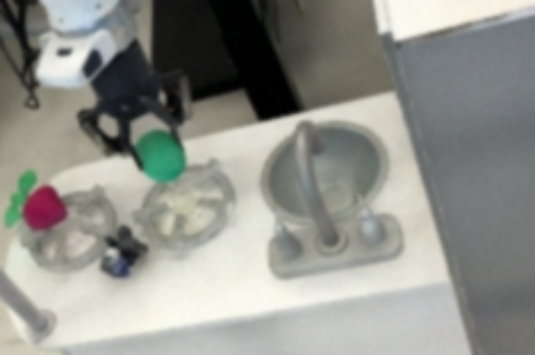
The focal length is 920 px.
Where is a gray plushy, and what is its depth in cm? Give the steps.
Pixel: (114, 267)
Opposite edges: (104, 272), (133, 236)
Size in pixels = sqrt((133 - 104)**2 + (272 - 236)**2) = 46 px
Physical size ~ 5.9 cm
Depth = focal length * physical size / size in pixels = 920 * 5.9 / 46 = 118.0 cm
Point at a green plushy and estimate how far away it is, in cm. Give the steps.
Pixel: (151, 146)
Opposite edges: (160, 129), (160, 182)
Size in pixels = 182 - 129 = 53 px
Physical size ~ 6.5 cm
Depth = focal length * physical size / size in pixels = 920 * 6.5 / 53 = 112.8 cm
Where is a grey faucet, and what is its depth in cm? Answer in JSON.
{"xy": [308, 130], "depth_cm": 101.1}
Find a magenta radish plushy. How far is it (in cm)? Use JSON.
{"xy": [42, 201], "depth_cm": 125.3}
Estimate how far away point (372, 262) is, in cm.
106.5
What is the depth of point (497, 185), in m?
0.91
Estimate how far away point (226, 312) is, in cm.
110.4
